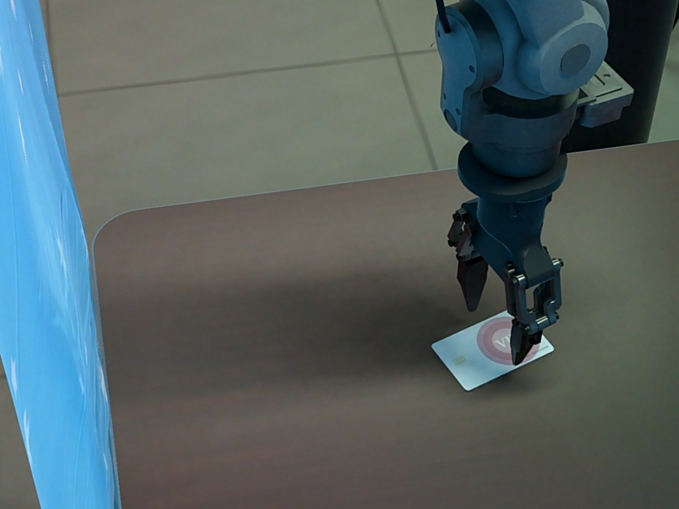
Depth-wise, which is further back, the spot at x=276, y=398 or the spot at x=519, y=160?
spot at x=276, y=398
From this vantage point, how far off is the spot at x=353, y=388? Answer in cm. Leave out the unit.
116
From the camera's point of view, which is nearer: the spot at x=222, y=279 or the spot at x=145, y=22?
spot at x=222, y=279
Find the depth of the spot at x=277, y=503. Answer in cm. Leave out the unit.
109
How far is the spot at x=353, y=388 to the spot at x=519, y=160? Answer in cm. Leave out the unit.
26
How far does the camera sit from the spot at x=447, y=265? Answer in cm. Leave out the unit.
125
